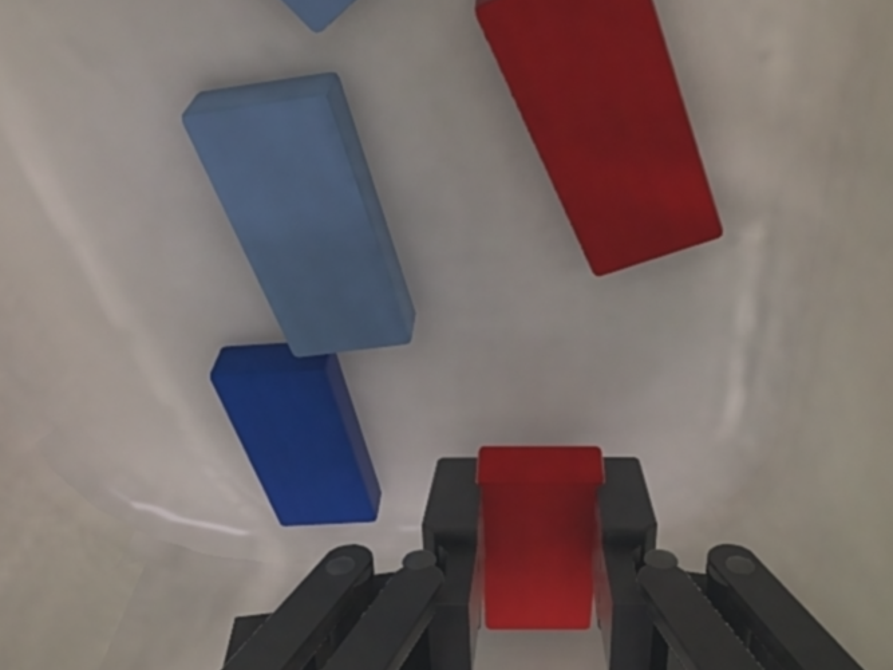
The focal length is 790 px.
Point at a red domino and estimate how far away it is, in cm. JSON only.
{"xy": [607, 176], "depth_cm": 10.5}
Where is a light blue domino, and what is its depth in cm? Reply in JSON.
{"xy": [297, 162], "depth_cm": 10.3}
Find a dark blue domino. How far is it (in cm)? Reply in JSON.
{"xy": [332, 465], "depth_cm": 14.4}
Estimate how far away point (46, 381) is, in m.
0.14
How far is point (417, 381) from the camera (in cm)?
14.1
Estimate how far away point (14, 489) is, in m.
0.14
